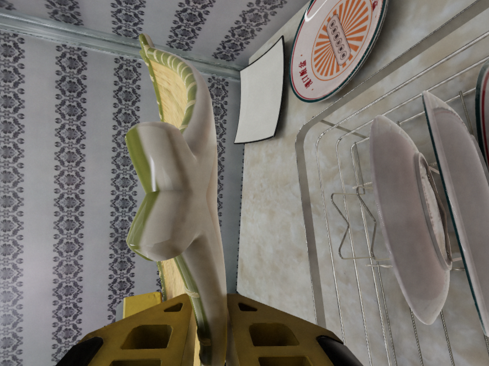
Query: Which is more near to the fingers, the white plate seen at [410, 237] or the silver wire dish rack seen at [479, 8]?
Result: The white plate is the nearer one.
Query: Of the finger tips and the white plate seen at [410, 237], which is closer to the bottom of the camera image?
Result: The finger tips are closer to the bottom edge than the white plate seen at [410, 237].
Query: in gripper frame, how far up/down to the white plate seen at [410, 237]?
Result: Move 1.6 cm down.
